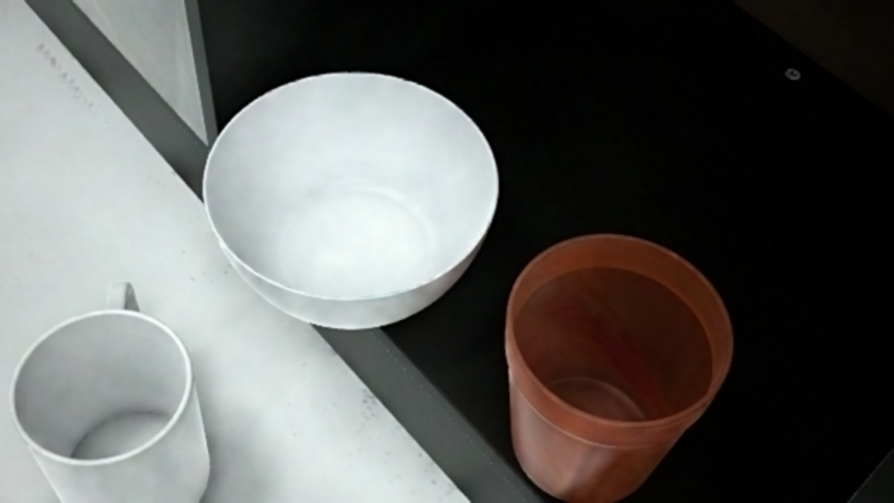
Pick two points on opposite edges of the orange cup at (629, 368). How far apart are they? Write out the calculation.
Real size: about 7.1 cm
Edge pixels: (508, 368), (728, 368)
Apparent size = 728 - 508 = 220 px
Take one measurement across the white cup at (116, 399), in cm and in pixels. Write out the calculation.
Real size: about 6.9 cm
Edge pixels: (11, 418), (195, 385)
Apparent size = sqrt((195 - 11)^2 + (418 - 385)^2) = 187 px
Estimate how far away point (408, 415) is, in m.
0.512
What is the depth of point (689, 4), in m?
0.594
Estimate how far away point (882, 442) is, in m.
0.448
